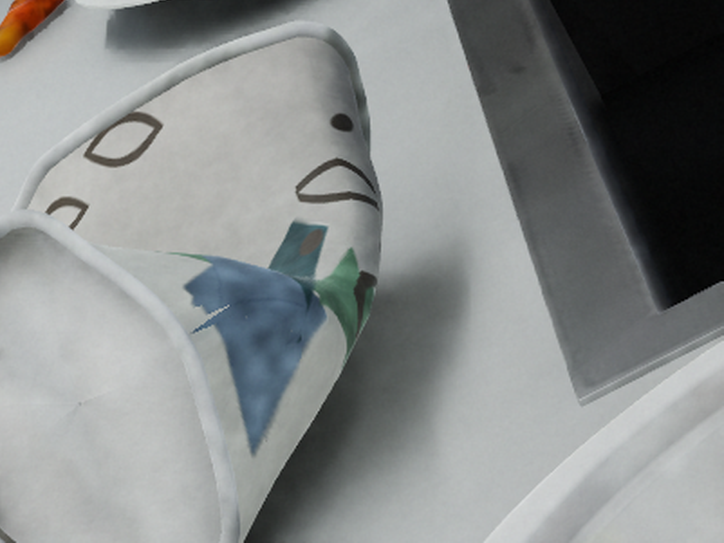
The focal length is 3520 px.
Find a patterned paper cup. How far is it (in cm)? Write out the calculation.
Location: (18, 350)
Edges: (7, 212), (326, 397)
Size in pixels = sqrt((326 - 7)^2 + (397 - 212)^2) = 369 px
True size ≈ 5.6 cm
Depth = focal length * true size / size in pixels = 3520 * 5.6 / 369 = 53.4 cm
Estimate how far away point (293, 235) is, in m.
0.571
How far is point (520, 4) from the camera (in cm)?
71.9
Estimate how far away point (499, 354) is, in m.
0.563
